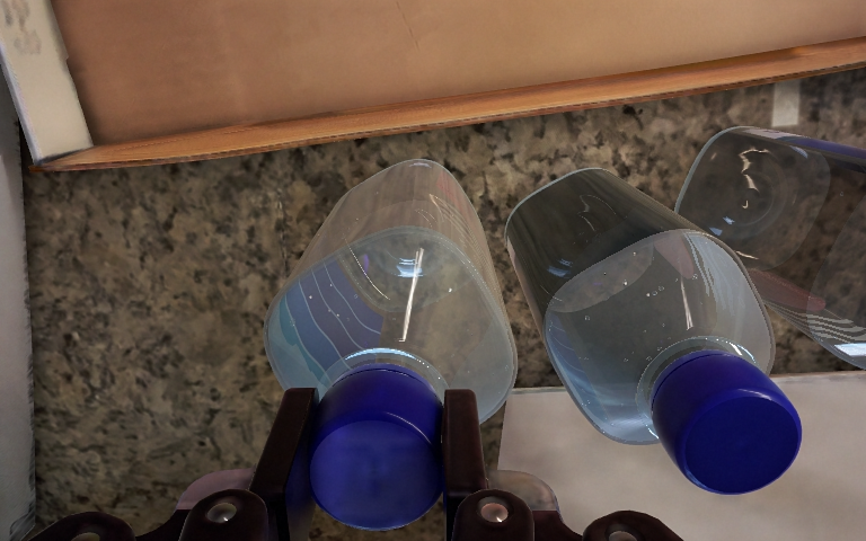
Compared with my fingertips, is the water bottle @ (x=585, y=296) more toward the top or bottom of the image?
Top.

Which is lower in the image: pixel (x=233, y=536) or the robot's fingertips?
Pixel (x=233, y=536).

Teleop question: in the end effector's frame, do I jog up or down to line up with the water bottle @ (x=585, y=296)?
Up.

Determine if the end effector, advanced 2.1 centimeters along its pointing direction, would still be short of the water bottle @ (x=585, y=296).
Yes.

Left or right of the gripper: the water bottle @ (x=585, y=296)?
Right.

